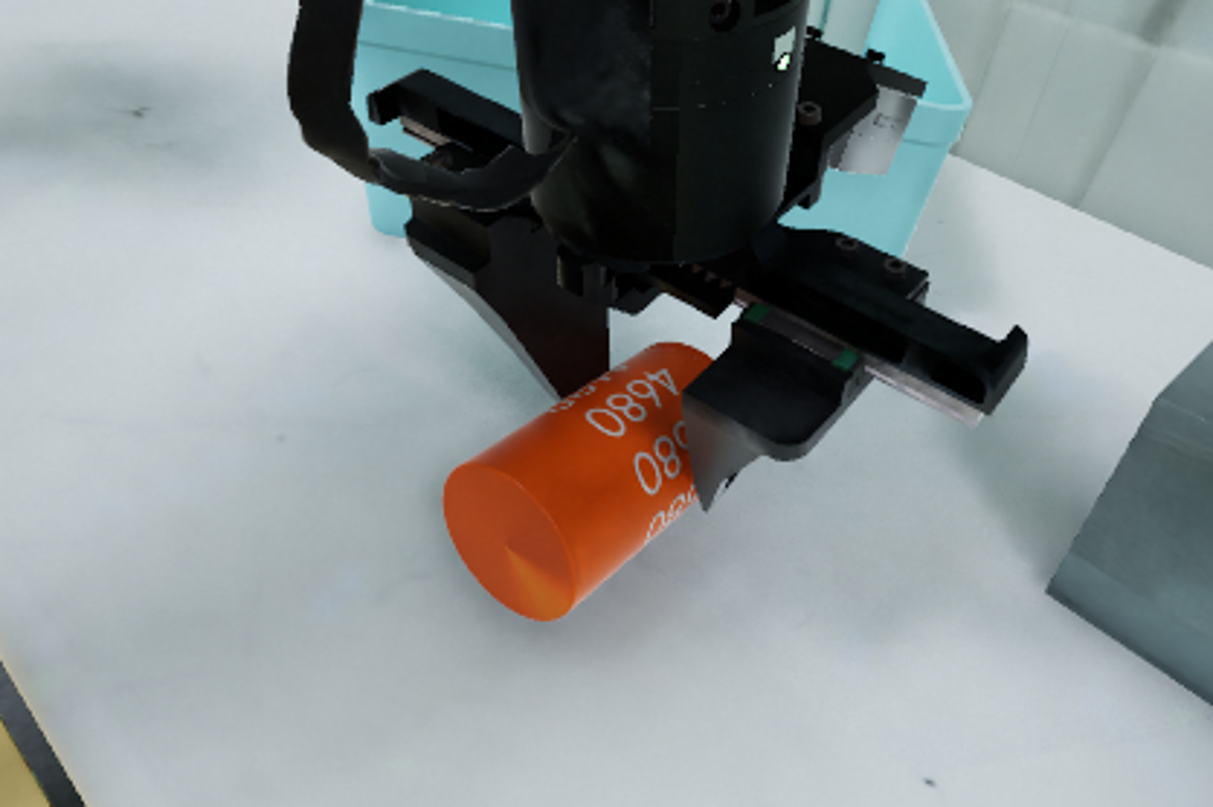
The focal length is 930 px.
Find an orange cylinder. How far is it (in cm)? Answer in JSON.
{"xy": [576, 457], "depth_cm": 23.1}
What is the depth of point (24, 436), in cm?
28.5
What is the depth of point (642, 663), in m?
0.25
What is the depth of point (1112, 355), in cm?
41.7
